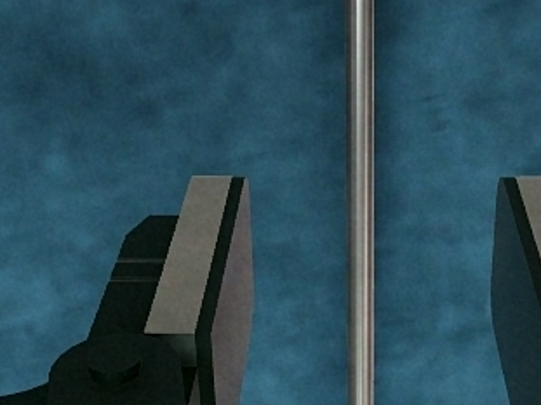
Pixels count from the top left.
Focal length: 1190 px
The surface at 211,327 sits 4.7 inches from the camera.
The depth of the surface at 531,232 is 5.2 inches.
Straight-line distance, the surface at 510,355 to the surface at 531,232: 0.6 inches.
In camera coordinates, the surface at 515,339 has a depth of 5.3 inches.
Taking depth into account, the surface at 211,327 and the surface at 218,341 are 0.2 inches apart.
